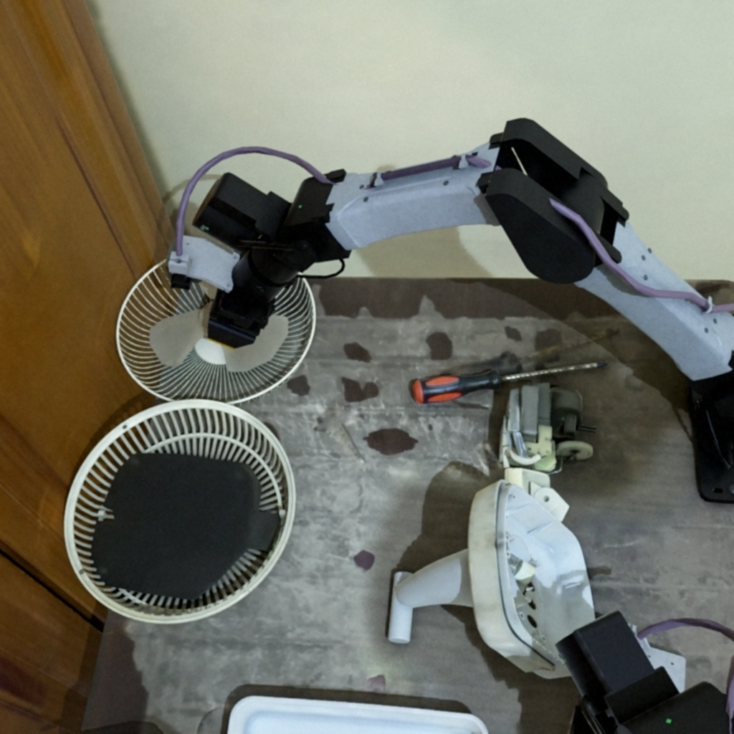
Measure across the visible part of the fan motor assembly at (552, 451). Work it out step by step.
True size ≈ 10.1 cm
Edges: (499, 441), (586, 458)
Size in the image = sqrt((586 - 499)^2 + (458 - 441)^2) = 89 px
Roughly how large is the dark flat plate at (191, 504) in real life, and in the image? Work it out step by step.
True size ≈ 18.2 cm
Edges: (114, 516), (275, 539)
Size in the image = sqrt((275 - 114)^2 + (539 - 516)^2) = 163 px
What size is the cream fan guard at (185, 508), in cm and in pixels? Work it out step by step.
True size ≈ 24.6 cm
Edges: (72, 565), (287, 458)
Size in the image = sqrt((287 - 72)^2 + (565 - 458)^2) = 240 px
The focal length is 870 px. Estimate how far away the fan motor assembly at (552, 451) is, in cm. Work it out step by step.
Distance from the camera = focal length * true size / size in the image = 870 * 10.1 / 89 = 98.7 cm
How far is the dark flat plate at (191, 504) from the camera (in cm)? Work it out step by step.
Distance from the camera = focal length * true size / size in the image = 870 * 18.2 / 163 = 97.1 cm
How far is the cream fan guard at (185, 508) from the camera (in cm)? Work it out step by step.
Distance from the camera = focal length * true size / size in the image = 870 * 24.6 / 240 = 89.2 cm
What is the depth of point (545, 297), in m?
1.097
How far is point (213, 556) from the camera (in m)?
0.922
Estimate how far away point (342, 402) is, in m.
1.038
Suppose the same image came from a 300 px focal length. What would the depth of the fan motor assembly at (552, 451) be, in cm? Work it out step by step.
Distance from the camera = focal length * true size / size in the image = 300 * 10.1 / 89 = 34.0 cm
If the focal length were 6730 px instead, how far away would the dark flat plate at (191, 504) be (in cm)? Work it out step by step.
Distance from the camera = focal length * true size / size in the image = 6730 * 18.2 / 163 = 751.4 cm
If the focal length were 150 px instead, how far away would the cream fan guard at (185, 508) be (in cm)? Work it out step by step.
Distance from the camera = focal length * true size / size in the image = 150 * 24.6 / 240 = 15.4 cm
